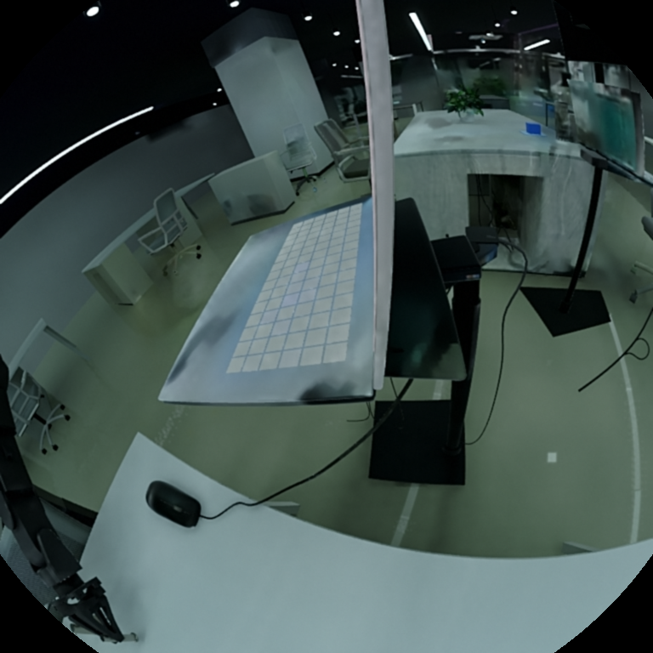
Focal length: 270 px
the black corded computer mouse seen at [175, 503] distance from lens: 11.5 inches
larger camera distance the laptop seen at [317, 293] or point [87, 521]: point [87, 521]
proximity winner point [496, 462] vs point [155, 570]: point [155, 570]
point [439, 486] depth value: 32.6 inches
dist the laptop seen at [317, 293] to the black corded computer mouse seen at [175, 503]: 13.9 inches
